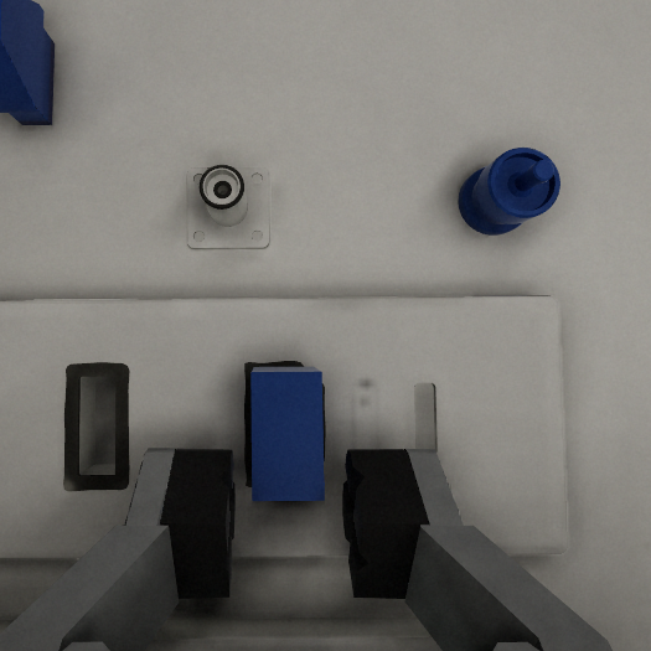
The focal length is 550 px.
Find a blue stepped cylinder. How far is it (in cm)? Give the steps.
Pixel: (501, 195)
Endpoints: (492, 162), (525, 221)
Apparent span = √((525 − 492)² + (221 − 162)²) = 68 px
Actual span ≈ 1.3 cm
Distance = focal length × actual span ÷ apparent span = 550 × 1.3 ÷ 68 = 10.5 cm
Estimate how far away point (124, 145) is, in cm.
12.0
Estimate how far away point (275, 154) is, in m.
0.12
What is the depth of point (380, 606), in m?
0.11
